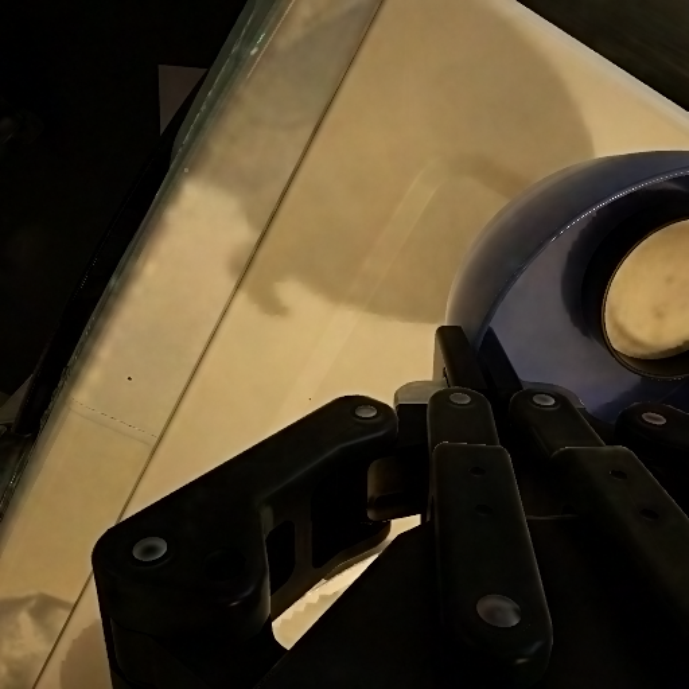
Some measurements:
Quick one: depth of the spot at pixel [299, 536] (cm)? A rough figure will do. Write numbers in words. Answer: Eleven centimetres
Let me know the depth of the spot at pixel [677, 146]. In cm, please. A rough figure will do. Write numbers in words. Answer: Twenty-five centimetres
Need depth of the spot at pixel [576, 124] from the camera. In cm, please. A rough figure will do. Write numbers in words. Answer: Twenty-four centimetres
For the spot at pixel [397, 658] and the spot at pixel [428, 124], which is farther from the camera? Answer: The spot at pixel [428, 124]
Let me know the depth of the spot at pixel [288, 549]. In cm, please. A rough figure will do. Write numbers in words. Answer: Eleven centimetres
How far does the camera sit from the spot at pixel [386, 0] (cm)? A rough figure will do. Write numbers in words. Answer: Twenty-three centimetres
